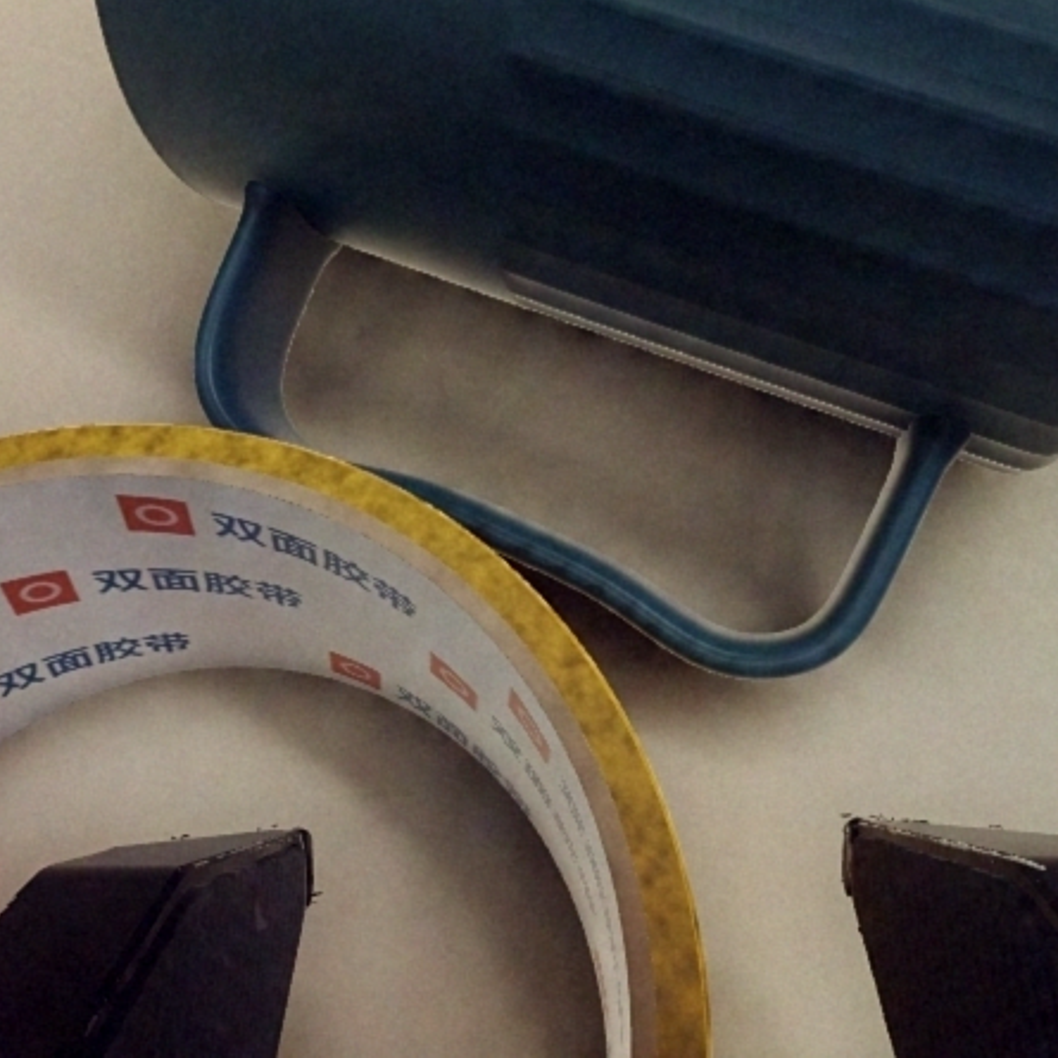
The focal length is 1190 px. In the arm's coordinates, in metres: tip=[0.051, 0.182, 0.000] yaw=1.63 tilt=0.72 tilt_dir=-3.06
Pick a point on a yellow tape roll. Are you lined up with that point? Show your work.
Yellow tape roll: pixel (286, 569)
Spot straight below the gripper: (557, 929)
Offset right in the image ≈ -0.024 m
Offset up in the image ≈ 0.025 m
Image right, in the arm's axes = (cos(yaw), sin(yaw)) = (cos(1.63), sin(1.63)) = (-0.059, 0.998)
Image up, in the arm's axes = (-sin(yaw), cos(yaw)) = (-0.998, -0.059)
Move = offset right × image right + offset up × image up = -0.024 × (-0.059, 0.998) + 0.025 × (-0.998, -0.059) = (-0.024, -0.025) m
New position = tip + move = (0.051, 0.182) + (-0.024, -0.025) = (0.027, 0.157) m
Length of the move = √((-0.024)² + (-0.025)²) = 0.035 m
Lined up (within 0.02 m)? 0.035 ≥ 0.02, so no
